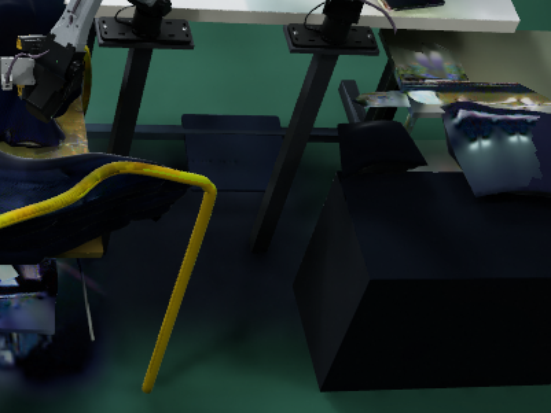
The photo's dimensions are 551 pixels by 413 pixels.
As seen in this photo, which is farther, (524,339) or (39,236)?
(524,339)

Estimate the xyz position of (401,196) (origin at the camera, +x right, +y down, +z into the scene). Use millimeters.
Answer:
(294, -23, 3337)

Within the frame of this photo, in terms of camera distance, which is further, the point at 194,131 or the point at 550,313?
the point at 194,131

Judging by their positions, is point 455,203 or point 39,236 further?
point 455,203

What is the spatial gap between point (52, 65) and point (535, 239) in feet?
4.171

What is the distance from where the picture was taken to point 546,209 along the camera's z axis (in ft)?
11.232

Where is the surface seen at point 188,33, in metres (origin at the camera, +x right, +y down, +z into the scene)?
(-0.188, -0.377, 3.066)

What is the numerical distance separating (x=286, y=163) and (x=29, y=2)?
0.782 metres

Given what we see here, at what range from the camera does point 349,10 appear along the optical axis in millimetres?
3115

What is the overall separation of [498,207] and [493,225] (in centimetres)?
6.2

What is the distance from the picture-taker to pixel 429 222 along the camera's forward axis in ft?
10.830

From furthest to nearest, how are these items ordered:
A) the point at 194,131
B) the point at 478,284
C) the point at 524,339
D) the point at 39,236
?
1. the point at 194,131
2. the point at 524,339
3. the point at 478,284
4. the point at 39,236

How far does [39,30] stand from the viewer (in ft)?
9.835

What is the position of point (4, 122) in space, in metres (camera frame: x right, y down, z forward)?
(-0.579, -0.179, 3.005)

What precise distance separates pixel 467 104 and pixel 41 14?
1050mm

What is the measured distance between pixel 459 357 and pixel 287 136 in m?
0.672

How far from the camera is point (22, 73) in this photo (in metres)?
2.800

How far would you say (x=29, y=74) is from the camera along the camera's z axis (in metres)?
2.811

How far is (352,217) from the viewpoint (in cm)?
325.5

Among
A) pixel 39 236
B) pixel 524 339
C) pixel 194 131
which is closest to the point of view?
pixel 39 236

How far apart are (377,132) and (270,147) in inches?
24.27

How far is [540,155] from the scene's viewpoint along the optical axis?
339.3cm

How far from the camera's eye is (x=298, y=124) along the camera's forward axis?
3.351 m
